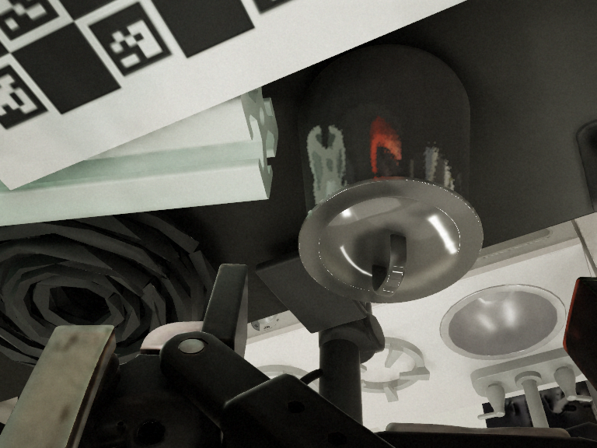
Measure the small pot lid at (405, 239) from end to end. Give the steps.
True size ≈ 5.4 cm
Opposite edges: (298, 239), (483, 239)
Size in the image = 483 − 298 = 185 px
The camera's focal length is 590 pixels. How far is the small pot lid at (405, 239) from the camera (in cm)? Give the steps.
Distance from the camera = focal length × true size ÷ size in the image = 590 × 5.4 ÷ 185 = 17.2 cm
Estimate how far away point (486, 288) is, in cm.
75.7
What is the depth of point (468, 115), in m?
0.206
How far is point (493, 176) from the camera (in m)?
0.245
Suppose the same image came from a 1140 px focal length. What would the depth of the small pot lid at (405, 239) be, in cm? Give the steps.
Distance from the camera = focal length × true size ÷ size in the image = 1140 × 5.4 ÷ 185 = 33.3 cm
